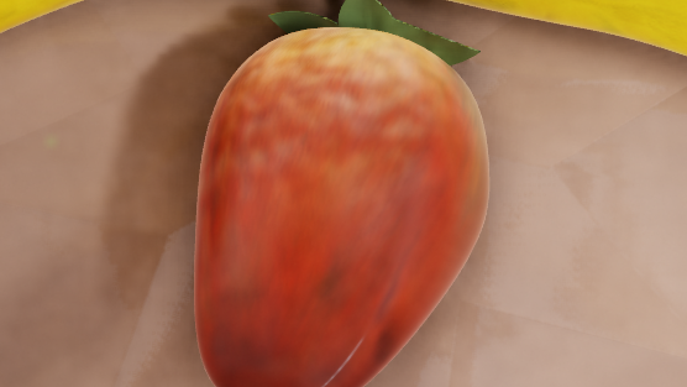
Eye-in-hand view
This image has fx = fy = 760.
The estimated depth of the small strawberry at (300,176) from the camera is 0.119 meters.
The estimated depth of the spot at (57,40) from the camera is 0.157 meters.
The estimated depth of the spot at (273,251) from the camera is 0.116 meters.
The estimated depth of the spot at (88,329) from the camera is 0.148 meters.
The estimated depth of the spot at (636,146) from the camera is 0.152 meters.
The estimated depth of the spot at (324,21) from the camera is 0.148 meters.
